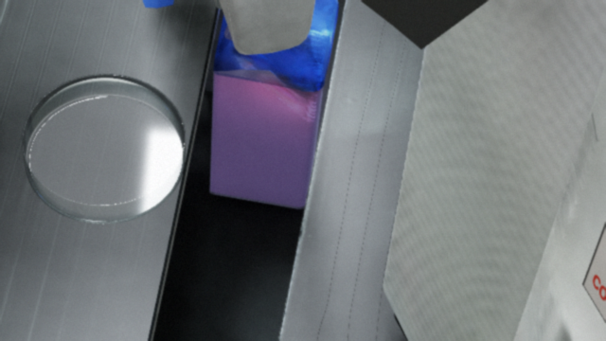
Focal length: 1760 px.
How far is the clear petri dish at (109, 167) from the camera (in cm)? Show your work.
Actual span: about 9.1 cm
Opposite edges: (22, 149), (185, 149)
Span in pixels = 185 - 22 = 163 px
Depth = focal length * actual span / span in pixels = 1760 * 9.1 / 163 = 98.3 cm
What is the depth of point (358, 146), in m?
1.004
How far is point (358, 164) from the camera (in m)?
0.996
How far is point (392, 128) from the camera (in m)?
1.012
